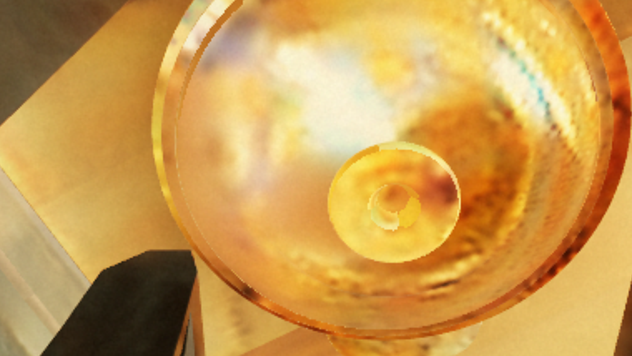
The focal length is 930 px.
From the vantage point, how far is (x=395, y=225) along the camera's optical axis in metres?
0.16

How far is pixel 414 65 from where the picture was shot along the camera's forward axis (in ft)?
0.51

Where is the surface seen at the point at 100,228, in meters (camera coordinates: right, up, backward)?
(-0.052, -0.012, -0.224)

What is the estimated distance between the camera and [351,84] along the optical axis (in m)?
0.15

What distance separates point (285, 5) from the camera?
15.6 centimetres

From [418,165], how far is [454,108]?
0.046ft

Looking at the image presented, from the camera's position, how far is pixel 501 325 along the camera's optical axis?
9.28 inches

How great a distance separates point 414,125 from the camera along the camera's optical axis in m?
0.16

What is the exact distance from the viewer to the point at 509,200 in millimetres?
165

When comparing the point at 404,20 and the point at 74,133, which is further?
the point at 74,133

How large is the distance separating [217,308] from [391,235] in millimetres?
90

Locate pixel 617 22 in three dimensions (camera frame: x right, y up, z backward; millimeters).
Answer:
(65, 34, -201)

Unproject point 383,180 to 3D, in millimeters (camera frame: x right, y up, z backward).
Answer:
(11, 0, -151)

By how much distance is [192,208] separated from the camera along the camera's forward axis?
17.6cm

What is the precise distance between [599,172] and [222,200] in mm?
71

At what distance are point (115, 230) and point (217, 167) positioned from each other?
68mm

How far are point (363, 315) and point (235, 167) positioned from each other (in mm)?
40

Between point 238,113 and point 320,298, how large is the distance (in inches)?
1.59

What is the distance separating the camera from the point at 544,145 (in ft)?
0.53
